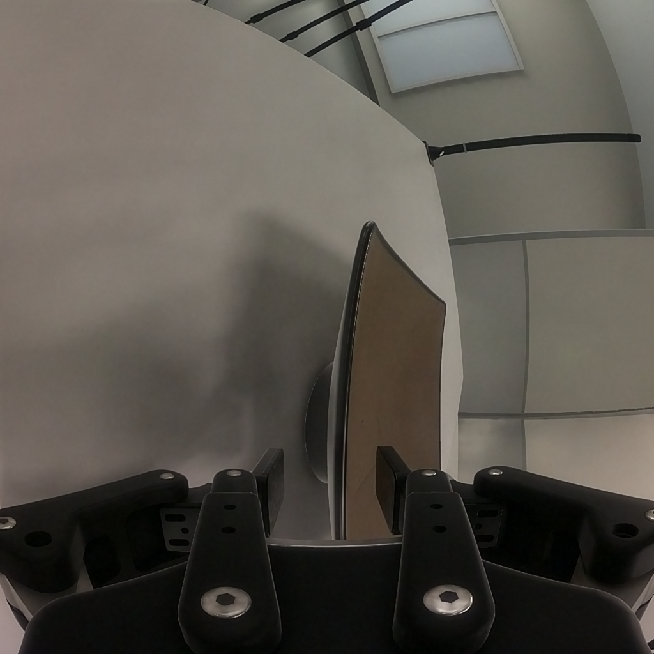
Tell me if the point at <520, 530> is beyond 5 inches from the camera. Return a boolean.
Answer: False
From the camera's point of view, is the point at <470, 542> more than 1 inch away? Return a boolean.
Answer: True
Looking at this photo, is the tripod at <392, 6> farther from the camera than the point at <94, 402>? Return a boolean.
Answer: True
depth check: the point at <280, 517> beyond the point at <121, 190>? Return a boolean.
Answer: True
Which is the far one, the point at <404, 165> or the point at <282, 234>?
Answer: The point at <404, 165>.
